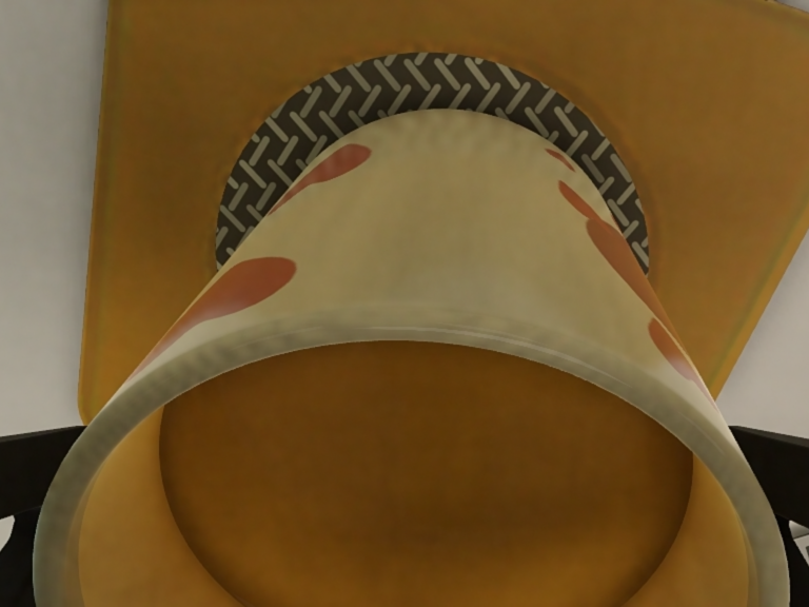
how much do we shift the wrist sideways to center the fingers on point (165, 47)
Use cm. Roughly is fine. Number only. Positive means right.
-5
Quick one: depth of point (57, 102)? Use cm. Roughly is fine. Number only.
15
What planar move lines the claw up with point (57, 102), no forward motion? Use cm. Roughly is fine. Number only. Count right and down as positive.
(-8, -5)
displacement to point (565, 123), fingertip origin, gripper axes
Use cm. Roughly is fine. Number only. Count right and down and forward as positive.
(3, -5, 5)
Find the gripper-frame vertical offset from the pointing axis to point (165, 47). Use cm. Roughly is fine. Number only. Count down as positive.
-7
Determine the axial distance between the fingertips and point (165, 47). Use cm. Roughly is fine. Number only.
5
